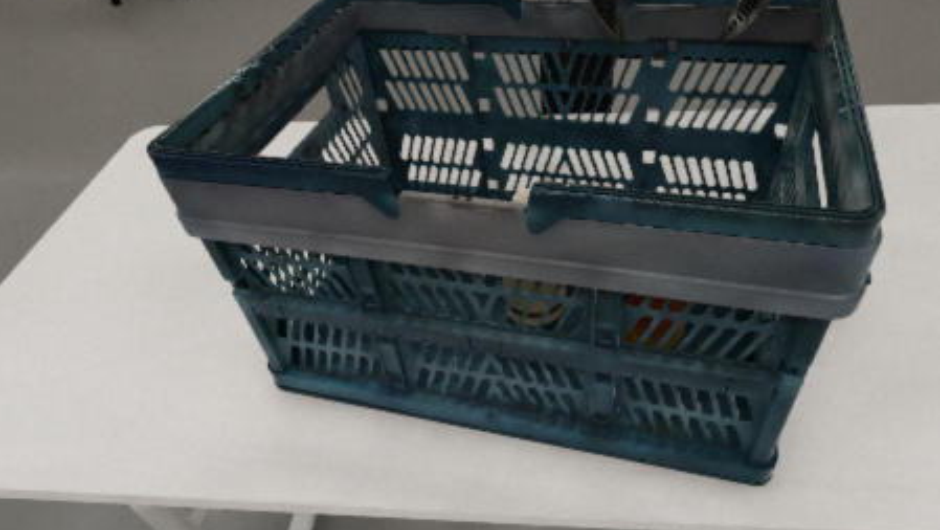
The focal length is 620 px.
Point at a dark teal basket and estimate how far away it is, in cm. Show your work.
Position in the image: (417, 246)
Edge pixels: (180, 221), (883, 237)
Apparent span = √((883 − 180)² + (237 − 221)²) = 703 px
Real span ≈ 42.3 cm
Distance from the camera = focal length × real span ÷ apparent span = 620 × 42.3 ÷ 703 = 37.3 cm
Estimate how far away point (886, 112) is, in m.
0.818
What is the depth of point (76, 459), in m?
0.537
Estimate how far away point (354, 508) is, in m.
0.488
